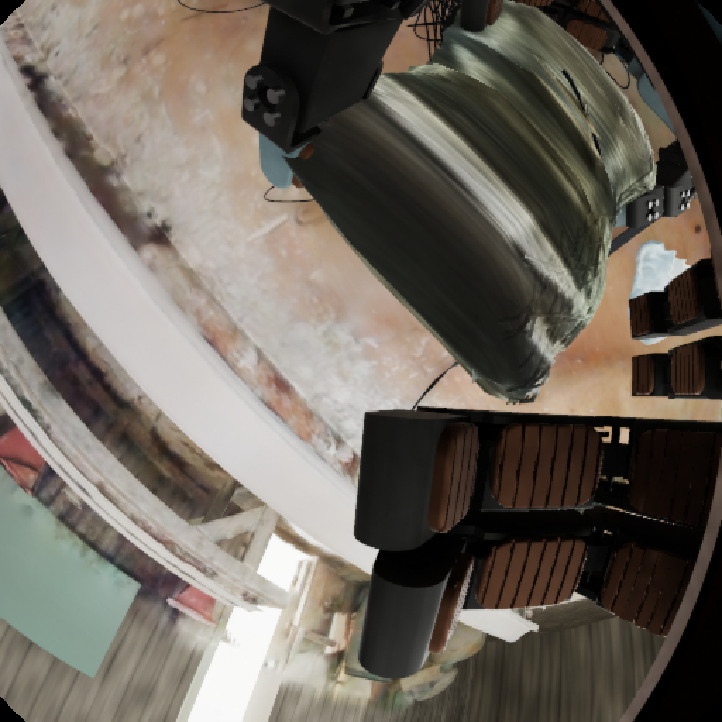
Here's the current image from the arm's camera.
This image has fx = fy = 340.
(1) The surface at (574, 480) or the surface at (677, 391), which one's closer?
Solution: the surface at (574, 480)
(2) Check: the surface at (514, 281) nearer than 0.2 metres to camera? Return a boolean.
Solution: true
(3) Let me know the depth of the surface at (471, 210).
Solution: 0.080 metres
(4) How far does the surface at (514, 264) lie from the point of view of this shot?
Solution: 0.085 metres
(5) How far away does the surface at (309, 157) sit from the point where this was shot?
Solution: 0.077 metres
(6) Could you estimate how far the surface at (602, 537) is from the camera?
Solution: 0.065 metres
